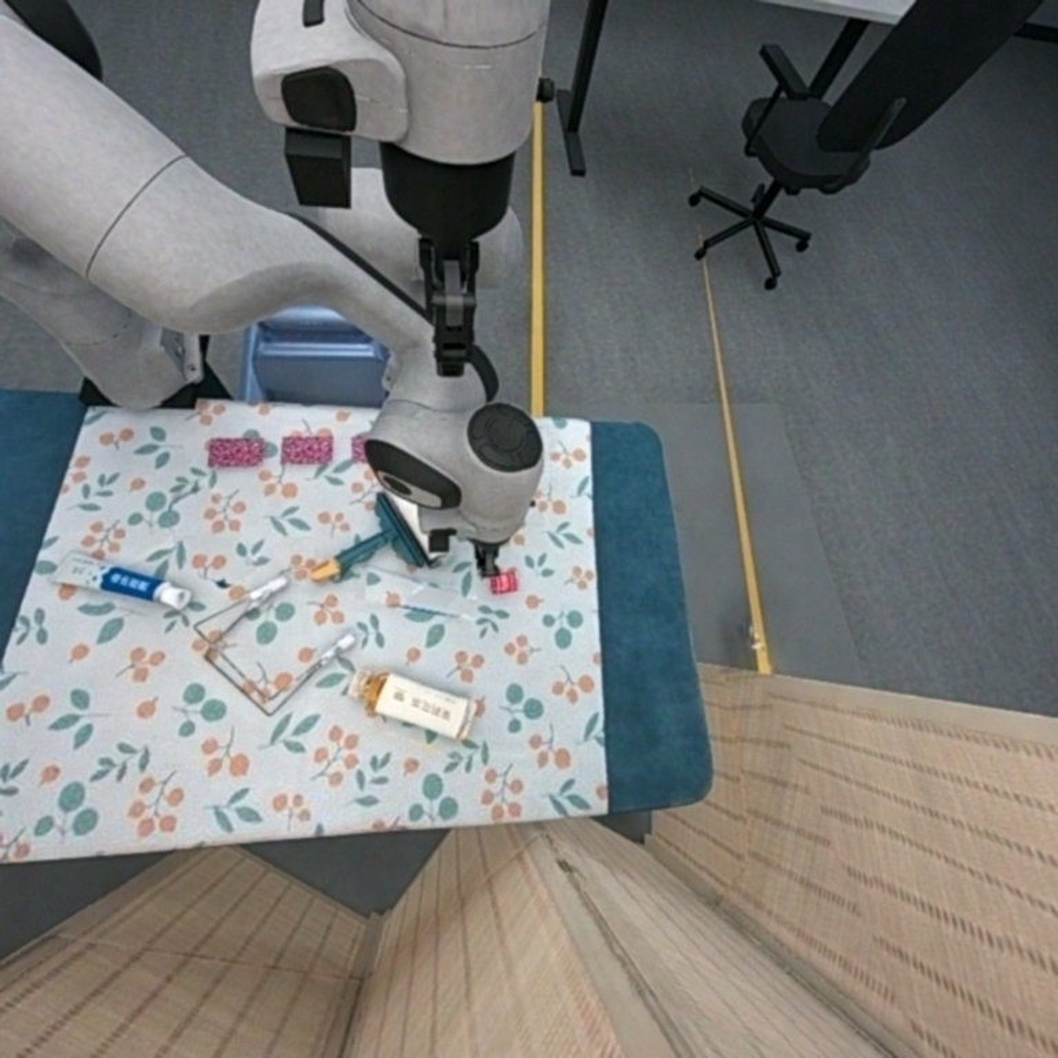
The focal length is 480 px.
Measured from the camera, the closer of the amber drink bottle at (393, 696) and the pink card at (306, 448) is the amber drink bottle.
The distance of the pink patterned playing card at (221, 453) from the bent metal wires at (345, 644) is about 16.1 inches.
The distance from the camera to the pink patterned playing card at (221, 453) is 32.6 inches.
